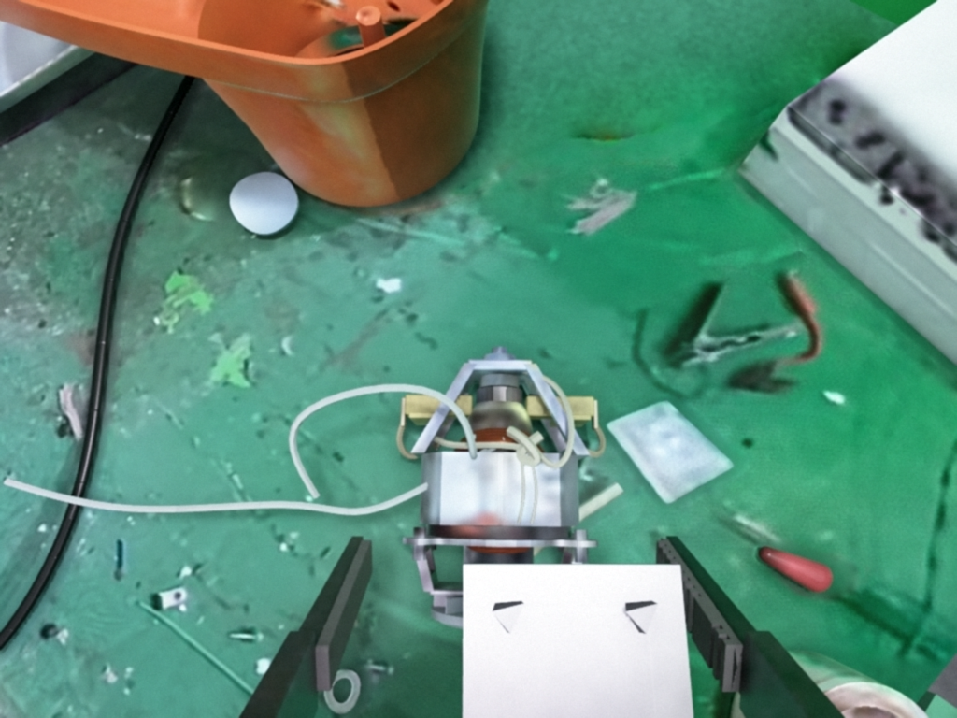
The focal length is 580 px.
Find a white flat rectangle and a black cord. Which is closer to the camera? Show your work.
White flat rectangle: at (654, 454), depth ≈ 30.1 cm
Black cord: at (178, 95), depth ≈ 35.5 cm
Depths: 30.1 < 35.5
Closer: white flat rectangle
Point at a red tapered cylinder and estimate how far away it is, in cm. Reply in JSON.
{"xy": [792, 563], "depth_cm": 28.1}
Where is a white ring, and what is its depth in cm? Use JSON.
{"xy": [342, 709], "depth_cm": 27.4}
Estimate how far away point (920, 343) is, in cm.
31.8
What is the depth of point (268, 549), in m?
0.295
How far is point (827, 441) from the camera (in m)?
0.306
